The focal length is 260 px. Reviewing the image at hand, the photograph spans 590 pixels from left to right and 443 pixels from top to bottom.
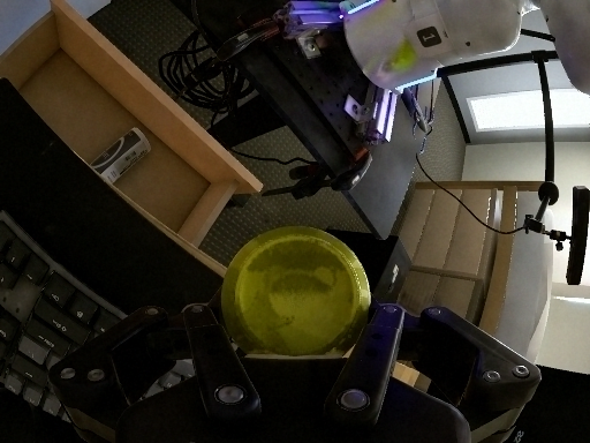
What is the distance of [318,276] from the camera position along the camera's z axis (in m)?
0.111

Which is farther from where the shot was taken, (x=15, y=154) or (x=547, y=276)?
(x=547, y=276)

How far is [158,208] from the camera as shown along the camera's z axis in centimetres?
35.2

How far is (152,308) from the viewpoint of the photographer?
9.2 centimetres

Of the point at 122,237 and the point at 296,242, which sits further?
the point at 122,237

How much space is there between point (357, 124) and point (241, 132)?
11.16 inches

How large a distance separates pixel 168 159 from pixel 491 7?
18.90 inches

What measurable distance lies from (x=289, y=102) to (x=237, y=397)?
35.3 cm

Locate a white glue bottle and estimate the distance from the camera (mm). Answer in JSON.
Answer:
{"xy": [116, 158], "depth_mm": 274}

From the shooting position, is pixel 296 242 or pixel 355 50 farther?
pixel 355 50

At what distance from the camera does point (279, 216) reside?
48.83 inches

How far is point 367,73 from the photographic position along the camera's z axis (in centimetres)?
33.1

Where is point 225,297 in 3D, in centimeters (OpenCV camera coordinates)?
(-3.0, 3.2, 10.5)

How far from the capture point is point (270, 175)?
1.194 m

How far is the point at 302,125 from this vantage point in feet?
1.151

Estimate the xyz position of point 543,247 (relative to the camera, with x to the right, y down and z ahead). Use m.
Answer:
(1.583, 0.165, 1.122)

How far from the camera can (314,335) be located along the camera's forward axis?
0.325ft

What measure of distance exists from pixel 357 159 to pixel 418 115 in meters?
0.307
